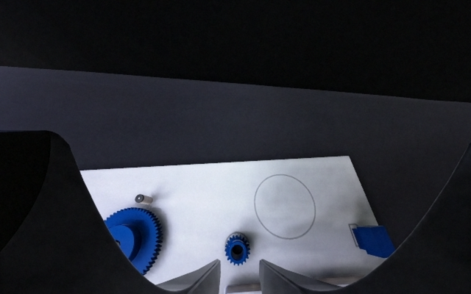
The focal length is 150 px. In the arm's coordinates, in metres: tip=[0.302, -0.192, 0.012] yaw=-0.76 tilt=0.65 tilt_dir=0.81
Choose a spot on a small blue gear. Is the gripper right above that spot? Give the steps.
Small blue gear: at (239, 259)
Where the gripper would land: (238, 252)
Error right in the picture ≈ 0.000 m
Error up in the picture ≈ -0.001 m
Picture right, in the arm's axes = (cos(yaw), sin(yaw)) = (cos(-0.76), sin(-0.76)) = (0.725, -0.689)
Picture up, in the arm's axes = (-sin(yaw), cos(yaw)) = (0.689, 0.725)
Move = error right · picture right + error up · picture up = 0.000 · (0.725, -0.689) + (-0.001) · (0.689, 0.725) = (-0.001, -0.001) m
Goal = tip + move = (0.302, -0.192) + (-0.001, -0.001) = (0.301, -0.193) m
Distance to move = √((-0.001)² + (-0.001)²) = 0.001 m
Lined up (within 0.02 m)? 0.001 < 0.02, so yes
